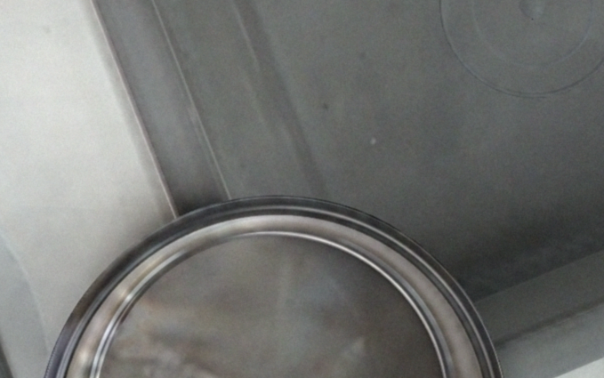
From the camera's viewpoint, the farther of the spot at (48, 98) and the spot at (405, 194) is the spot at (405, 194).
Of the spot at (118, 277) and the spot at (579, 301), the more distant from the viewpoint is the spot at (579, 301).
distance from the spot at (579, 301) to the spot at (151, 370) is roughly 10.7 centimetres
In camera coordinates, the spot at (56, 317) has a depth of 24.5 centimetres.
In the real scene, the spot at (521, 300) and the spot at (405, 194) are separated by 5.3 centimetres, point to point.
